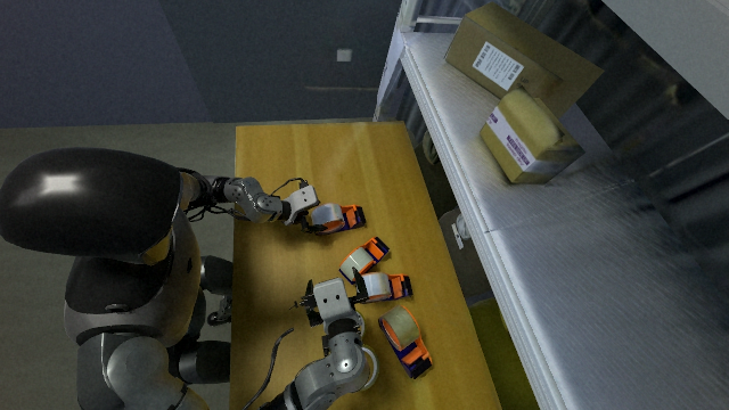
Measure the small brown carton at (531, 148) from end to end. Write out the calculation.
True size ≈ 20.3 cm
Endpoints: (496, 106), (555, 175)
Apparent size = √((555 - 496)² + (175 - 106)²) = 91 px
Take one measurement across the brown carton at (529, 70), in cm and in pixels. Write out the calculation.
True size ≈ 36.2 cm
Endpoints: (458, 26), (576, 100)
Apparent size = √((576 - 458)² + (100 - 26)²) = 139 px
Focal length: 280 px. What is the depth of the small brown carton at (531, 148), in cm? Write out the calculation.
Distance from the camera = focal length × true size / apparent size = 280 × 20.3 / 91 = 62.5 cm
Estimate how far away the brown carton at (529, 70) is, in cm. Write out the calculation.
Distance from the camera = focal length × true size / apparent size = 280 × 36.2 / 139 = 72.9 cm
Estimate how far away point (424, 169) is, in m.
1.174
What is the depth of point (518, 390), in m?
0.800
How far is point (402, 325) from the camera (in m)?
0.635
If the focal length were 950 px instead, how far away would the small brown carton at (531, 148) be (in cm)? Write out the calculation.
Distance from the camera = focal length × true size / apparent size = 950 × 20.3 / 91 = 211.9 cm
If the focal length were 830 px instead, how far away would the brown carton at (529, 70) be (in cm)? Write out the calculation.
Distance from the camera = focal length × true size / apparent size = 830 × 36.2 / 139 = 216.2 cm
